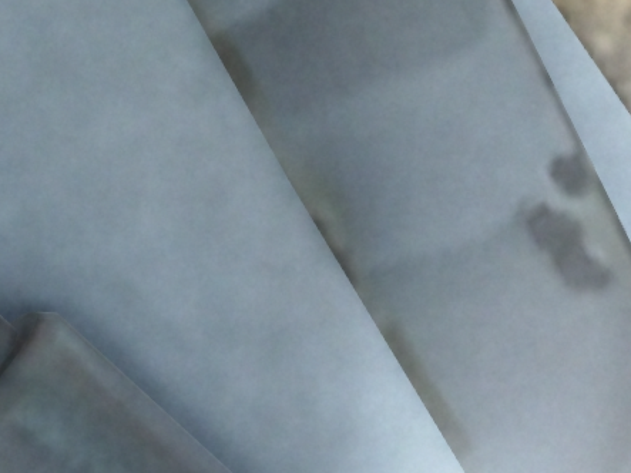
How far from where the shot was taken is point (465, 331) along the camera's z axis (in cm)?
12.1

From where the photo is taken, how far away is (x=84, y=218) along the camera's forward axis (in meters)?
0.118

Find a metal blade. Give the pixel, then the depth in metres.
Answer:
(442, 151), 0.115 metres

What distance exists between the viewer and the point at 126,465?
0.368 feet

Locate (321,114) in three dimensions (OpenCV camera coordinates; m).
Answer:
(0.000, -0.010, 0.114)

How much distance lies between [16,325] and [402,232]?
0.105ft

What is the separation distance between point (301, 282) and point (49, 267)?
21 mm

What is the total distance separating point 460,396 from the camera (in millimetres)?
124

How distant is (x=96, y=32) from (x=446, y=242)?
0.032 meters

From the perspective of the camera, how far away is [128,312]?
0.400 ft

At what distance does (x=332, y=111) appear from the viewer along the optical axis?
0.113 metres

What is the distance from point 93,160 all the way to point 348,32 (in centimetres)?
2.3

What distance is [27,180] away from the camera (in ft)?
0.385

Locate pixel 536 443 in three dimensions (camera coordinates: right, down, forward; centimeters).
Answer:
(1.9, 1.8, 12.5)

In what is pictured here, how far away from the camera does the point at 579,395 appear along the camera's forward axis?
0.123 metres
